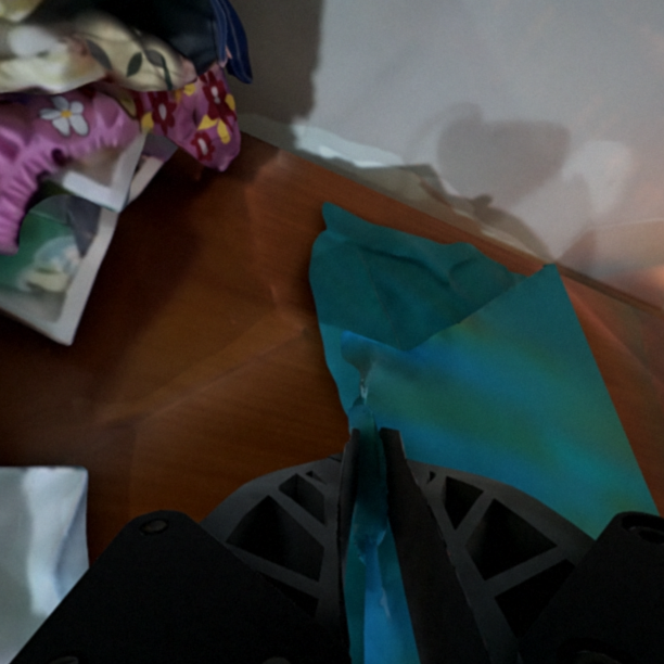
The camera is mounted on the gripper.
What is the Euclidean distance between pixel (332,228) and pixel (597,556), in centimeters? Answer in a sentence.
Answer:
The distance from pixel (332,228) to pixel (597,556) is 23.8 centimeters.
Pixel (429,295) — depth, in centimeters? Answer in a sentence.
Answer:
Seen from the camera, pixel (429,295) lies at a depth of 26.5 centimeters.
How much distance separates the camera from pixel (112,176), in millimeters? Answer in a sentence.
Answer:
Along the camera's viewing axis, pixel (112,176) is 164 millimeters out.
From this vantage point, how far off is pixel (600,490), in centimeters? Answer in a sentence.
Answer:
The distance between the lens and pixel (600,490) is 14.6 centimeters.
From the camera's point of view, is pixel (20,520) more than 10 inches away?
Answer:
no
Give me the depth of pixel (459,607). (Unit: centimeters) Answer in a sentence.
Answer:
Looking through the camera, pixel (459,607) is about 5.2 centimeters away.
